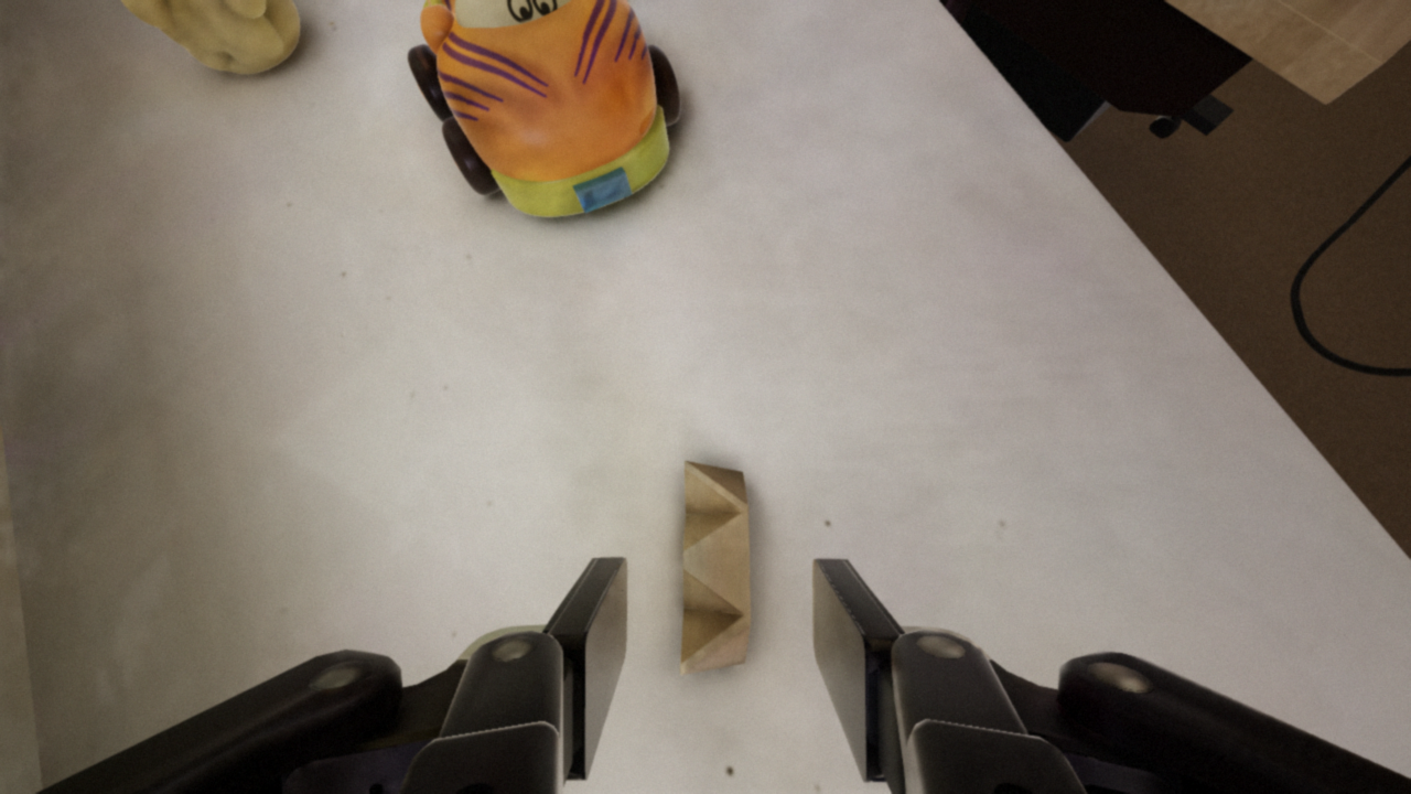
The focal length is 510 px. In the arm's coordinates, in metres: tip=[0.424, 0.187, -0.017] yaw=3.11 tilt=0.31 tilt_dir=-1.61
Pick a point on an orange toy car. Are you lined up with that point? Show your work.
Orange toy car: at (548, 139)
Where the gripper would land: (713, 585)
Gap right in the picture ≈ -0.059 m
Gap up in the picture ≈ 0.152 m
Picture right, in the arm's axes = (cos(yaw), sin(yaw)) = (cos(3.11), sin(3.11)) = (-1.000, 0.032)
Picture up, in the arm's axes = (-sin(yaw), cos(yaw)) = (-0.032, -1.000)
Move = gap right · picture right + gap up · picture up = -0.059 · (-1.000, 0.032) + 0.152 · (-0.032, -1.000) = (0.054, -0.154) m
New position = tip + move = (0.424, 0.187) + (0.054, -0.154) = (0.478, 0.033) m
Length of the move = √(0.054² + (-0.154)²) = 0.163 m
Lined up (within 0.02 m)? 0.163 ≥ 0.02, so no
